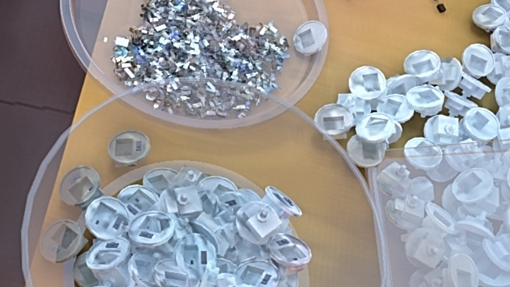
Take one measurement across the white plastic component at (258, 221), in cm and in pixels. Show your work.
True span ≈ 3.0 cm
Edge pixels: (242, 238), (272, 208)
Apparent span = √((272 − 242)² + (238 − 208)²) = 42 px
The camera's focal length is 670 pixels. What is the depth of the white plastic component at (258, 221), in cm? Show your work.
Distance = focal length × true span ÷ apparent span = 670 × 3.0 ÷ 42 = 47.9 cm
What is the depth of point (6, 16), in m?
1.177
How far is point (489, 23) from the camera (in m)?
0.670
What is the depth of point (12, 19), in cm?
117.8
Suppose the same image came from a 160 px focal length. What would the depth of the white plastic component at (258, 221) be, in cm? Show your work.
Distance = focal length × true span ÷ apparent span = 160 × 3.0 ÷ 42 = 11.4 cm
